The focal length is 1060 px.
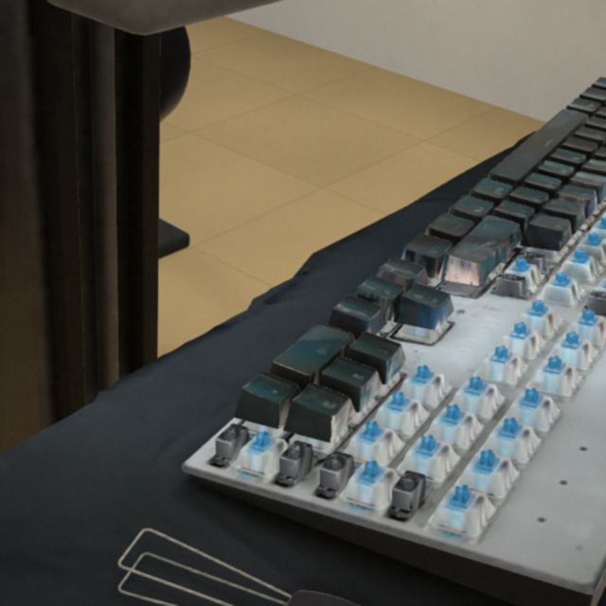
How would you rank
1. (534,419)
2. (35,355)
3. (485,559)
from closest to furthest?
1. (485,559)
2. (534,419)
3. (35,355)

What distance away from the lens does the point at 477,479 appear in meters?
0.309

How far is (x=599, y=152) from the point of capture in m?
0.526

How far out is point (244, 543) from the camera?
1.040 ft

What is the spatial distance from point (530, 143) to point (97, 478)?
308mm

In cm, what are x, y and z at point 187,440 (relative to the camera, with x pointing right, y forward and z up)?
(-3.9, 35.6, -4.6)

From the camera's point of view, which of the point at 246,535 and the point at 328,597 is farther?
the point at 246,535

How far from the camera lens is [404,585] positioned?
0.308m

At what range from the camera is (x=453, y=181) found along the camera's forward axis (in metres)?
0.556

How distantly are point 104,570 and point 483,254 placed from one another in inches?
8.08

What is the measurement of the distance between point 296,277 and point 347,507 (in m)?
0.169

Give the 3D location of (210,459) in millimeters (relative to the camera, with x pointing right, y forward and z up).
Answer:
(-29, 335, -50)

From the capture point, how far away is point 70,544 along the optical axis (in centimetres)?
31.1

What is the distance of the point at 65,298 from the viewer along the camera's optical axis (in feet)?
2.188

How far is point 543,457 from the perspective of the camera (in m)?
0.323

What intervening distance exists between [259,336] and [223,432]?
0.083 m

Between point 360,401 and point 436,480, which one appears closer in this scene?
point 436,480
